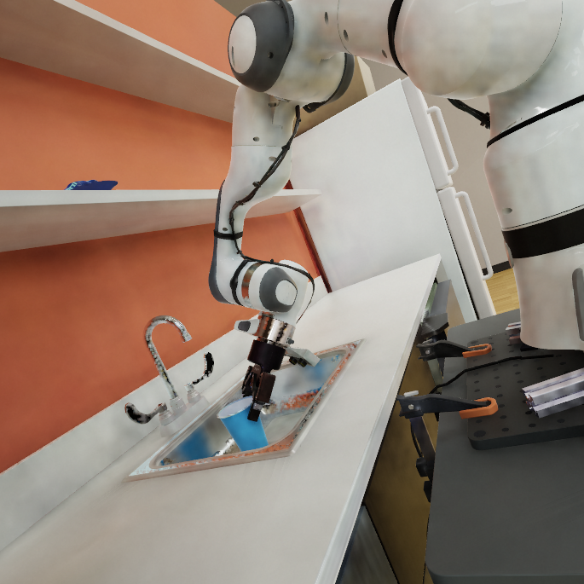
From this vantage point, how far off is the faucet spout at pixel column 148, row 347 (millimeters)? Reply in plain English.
Approximately 899 mm.
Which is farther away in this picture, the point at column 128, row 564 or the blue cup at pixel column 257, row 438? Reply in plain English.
The blue cup at pixel column 257, row 438 is deeper.
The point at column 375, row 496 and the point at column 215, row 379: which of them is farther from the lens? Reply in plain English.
The point at column 215, row 379 is more distant.
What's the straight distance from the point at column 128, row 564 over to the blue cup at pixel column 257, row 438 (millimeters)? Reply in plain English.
About 405 mm.
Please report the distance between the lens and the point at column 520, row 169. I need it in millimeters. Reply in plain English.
I'd estimate 420 mm.
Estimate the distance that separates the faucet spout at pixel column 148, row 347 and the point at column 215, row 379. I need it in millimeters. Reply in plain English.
About 332 mm, straight-line.
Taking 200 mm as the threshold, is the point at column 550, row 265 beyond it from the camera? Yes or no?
yes
